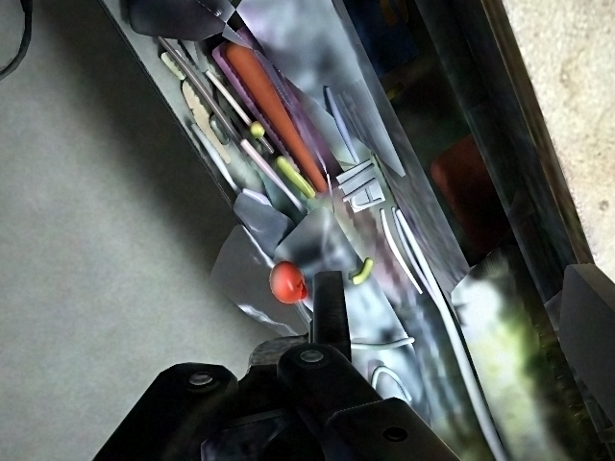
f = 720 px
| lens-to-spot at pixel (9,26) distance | 106.6 centimeters |
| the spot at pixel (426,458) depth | 9.0 centimeters |
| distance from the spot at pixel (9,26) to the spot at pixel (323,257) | 81.7 centimeters |
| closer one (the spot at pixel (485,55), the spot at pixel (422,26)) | the spot at pixel (485,55) |
